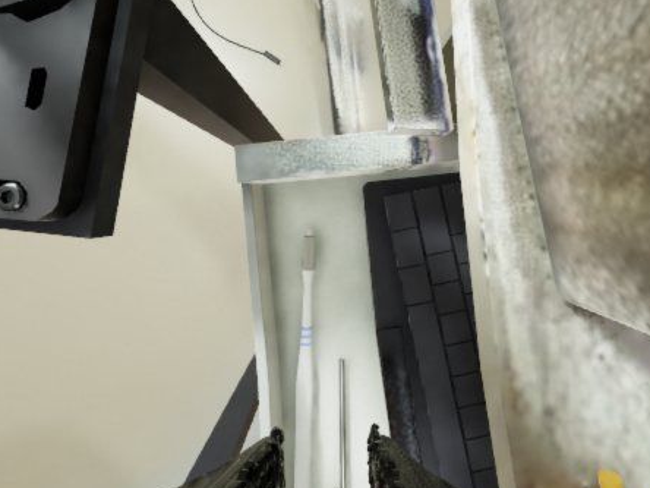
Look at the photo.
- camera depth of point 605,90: 73 mm
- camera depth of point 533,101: 101 mm
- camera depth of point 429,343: 220 mm
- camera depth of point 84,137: 116 mm
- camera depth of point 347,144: 164 mm
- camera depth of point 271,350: 229 mm
